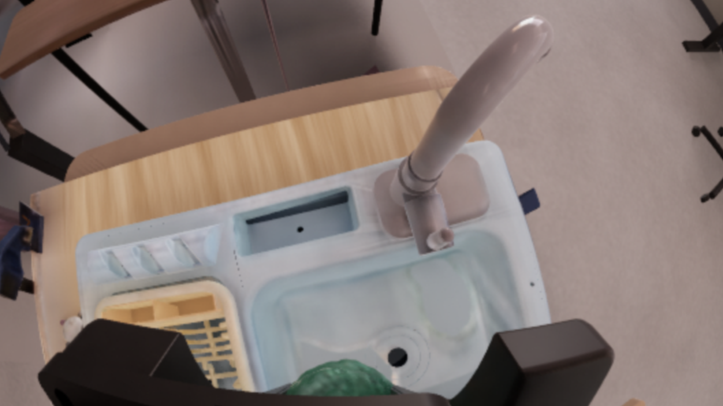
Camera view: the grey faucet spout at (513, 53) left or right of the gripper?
right

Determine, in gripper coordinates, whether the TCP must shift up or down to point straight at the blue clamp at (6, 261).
down

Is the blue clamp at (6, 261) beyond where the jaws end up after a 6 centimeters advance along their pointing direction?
yep

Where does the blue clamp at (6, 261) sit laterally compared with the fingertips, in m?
0.386 meters to the left

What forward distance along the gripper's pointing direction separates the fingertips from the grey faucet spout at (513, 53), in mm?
16 millimeters

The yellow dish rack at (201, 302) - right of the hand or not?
nope

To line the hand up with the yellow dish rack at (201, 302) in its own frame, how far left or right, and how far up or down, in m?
0.119 meters to the left, 0.046 meters down

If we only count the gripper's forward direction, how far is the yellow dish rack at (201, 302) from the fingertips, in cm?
12.7 centimeters

